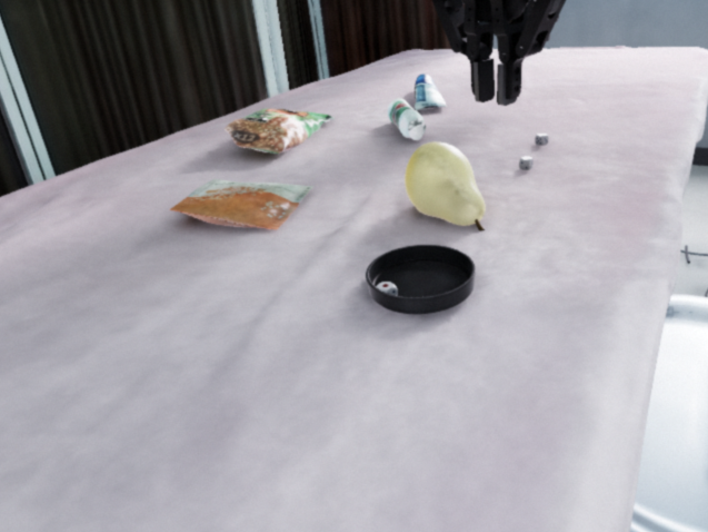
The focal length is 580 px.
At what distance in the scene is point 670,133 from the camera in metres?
0.688

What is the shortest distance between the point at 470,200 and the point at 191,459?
31.8 centimetres

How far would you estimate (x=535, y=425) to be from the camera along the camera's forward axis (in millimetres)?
301

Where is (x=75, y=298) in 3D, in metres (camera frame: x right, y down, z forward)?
(-0.222, 0.025, 0.489)

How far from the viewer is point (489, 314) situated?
1.303 ft

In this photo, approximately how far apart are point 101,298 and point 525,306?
13.02 inches

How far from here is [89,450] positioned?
33.1 centimetres

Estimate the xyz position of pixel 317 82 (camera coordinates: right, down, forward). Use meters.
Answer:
(-0.073, -0.384, 1.205)

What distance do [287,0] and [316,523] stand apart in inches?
47.25

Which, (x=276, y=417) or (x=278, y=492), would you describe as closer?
(x=278, y=492)

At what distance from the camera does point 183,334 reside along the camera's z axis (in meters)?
0.421

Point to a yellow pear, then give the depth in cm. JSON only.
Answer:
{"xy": [446, 185], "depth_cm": 51.9}

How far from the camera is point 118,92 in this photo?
0.903 metres

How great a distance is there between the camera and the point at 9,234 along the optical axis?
0.622m

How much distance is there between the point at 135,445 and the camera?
0.327m

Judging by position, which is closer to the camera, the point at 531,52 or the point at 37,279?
the point at 531,52

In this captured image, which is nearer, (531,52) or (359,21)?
(531,52)

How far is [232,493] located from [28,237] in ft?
1.428
